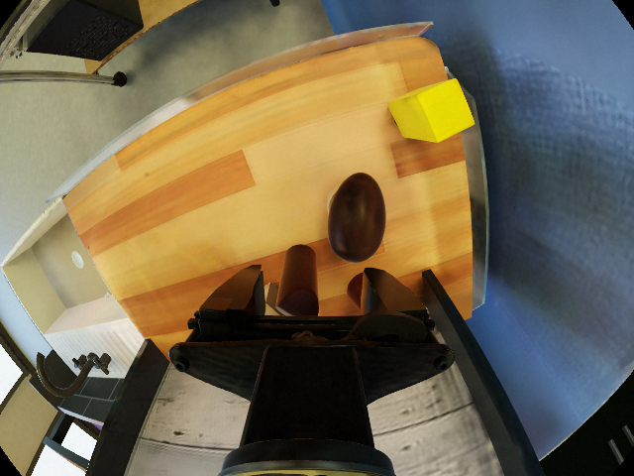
**Range to pixel x=364, y=336?**
Approximately 8.4 cm.

**how far away is the yellow block near x=453, y=114 from the camera in this shot**
About 12.1 cm from the camera.

**Can you tell if the dark brown egg-shaped block near x=359, y=202 is more than 30 cm away from the camera?**
No.

**What's the range from the camera to pixel x=268, y=349?**
I'd estimate 7.3 cm.

**Need the farther of pixel x=218, y=217 and pixel x=389, y=94 from the camera.**
Pixel x=218, y=217 is further away.

**Say which is nearer to the lens: pixel x=327, y=261 or pixel x=345, y=90.**
Pretty sure it's pixel x=345, y=90.

